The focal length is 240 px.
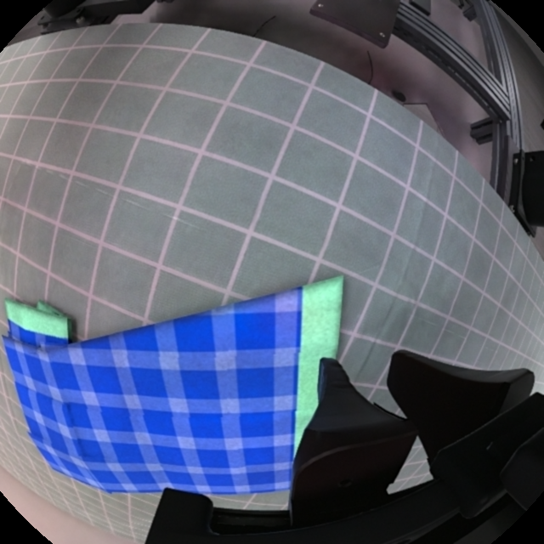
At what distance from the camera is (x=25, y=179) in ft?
0.374

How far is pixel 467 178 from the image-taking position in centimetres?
15.9

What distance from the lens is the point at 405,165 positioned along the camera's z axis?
5.93 inches

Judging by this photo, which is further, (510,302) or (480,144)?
(480,144)

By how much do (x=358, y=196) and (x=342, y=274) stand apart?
5.4 centimetres

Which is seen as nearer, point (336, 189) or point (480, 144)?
point (336, 189)

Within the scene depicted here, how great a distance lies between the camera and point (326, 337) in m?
0.157

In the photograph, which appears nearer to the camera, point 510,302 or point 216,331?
point 216,331

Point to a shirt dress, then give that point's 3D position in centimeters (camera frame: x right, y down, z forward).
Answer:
(151, 426), at (-9.8, 12.6, 15.1)

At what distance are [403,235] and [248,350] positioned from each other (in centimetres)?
13.7

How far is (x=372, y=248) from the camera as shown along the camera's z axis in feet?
0.514

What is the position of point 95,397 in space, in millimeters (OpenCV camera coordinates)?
(-142, 101, 138)

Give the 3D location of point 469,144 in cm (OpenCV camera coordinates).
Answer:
(34.9, -22.4, 28.0)

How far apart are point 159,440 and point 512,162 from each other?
0.495m

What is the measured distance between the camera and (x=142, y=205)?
13.4 cm

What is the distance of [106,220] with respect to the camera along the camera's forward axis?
0.132 metres

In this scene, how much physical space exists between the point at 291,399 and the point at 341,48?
44.0cm

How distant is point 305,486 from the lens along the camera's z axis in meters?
0.035
